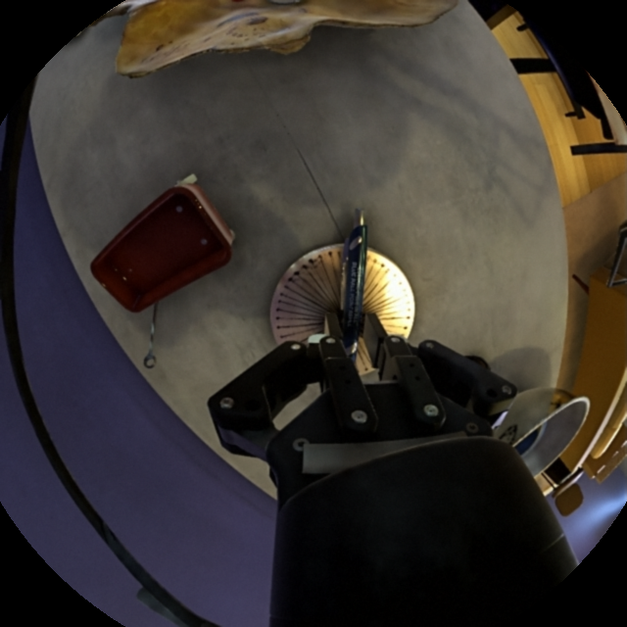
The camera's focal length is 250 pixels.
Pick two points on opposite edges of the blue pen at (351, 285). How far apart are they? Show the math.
Actual span ≈ 1.6 cm
Opposite edges: (340, 285), (364, 287)
Apparent span = √((364 − 340)² + (287 − 285)²) = 24 px
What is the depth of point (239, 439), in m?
0.08
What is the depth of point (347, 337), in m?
0.17
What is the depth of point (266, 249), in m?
0.16
